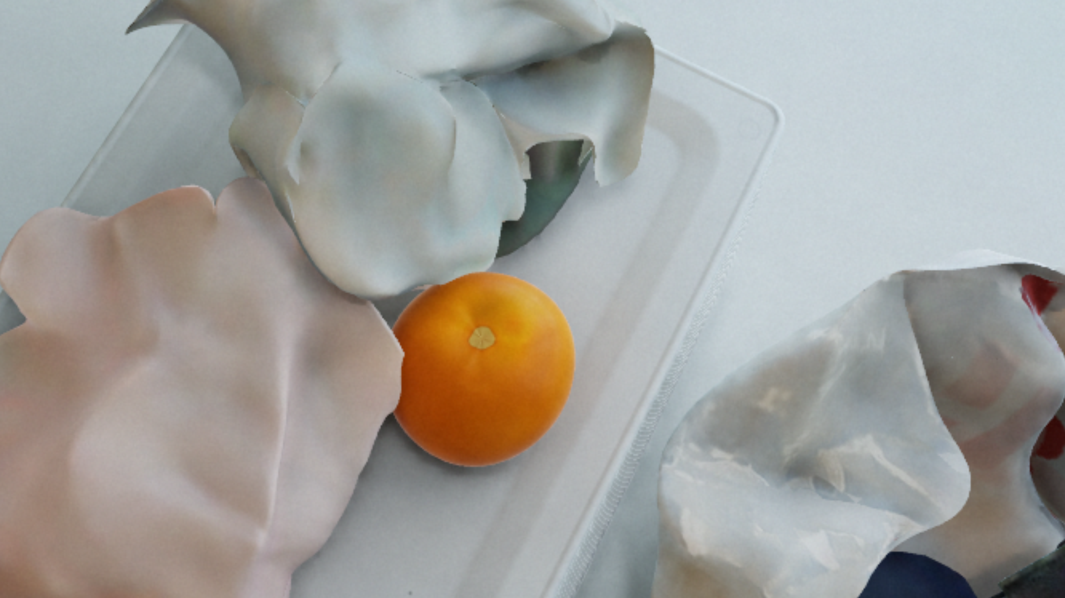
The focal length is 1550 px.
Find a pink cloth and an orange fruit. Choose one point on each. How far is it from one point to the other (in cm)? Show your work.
Pink cloth: at (245, 442), depth ≈ 58.2 cm
Orange fruit: at (496, 352), depth ≈ 60.3 cm
Difference in the image plane ≈ 10.0 cm
Depth difference = 60.3 - 58.2 = 2.1 cm
Distance = √(difference in the image plane² + depth difference²) = √(10.0² + 2.1²) = 10.2 cm
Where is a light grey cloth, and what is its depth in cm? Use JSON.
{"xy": [403, 45], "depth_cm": 59.1}
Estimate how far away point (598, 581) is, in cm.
79.1
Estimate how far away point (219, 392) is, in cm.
58.9
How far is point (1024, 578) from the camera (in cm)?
63.8
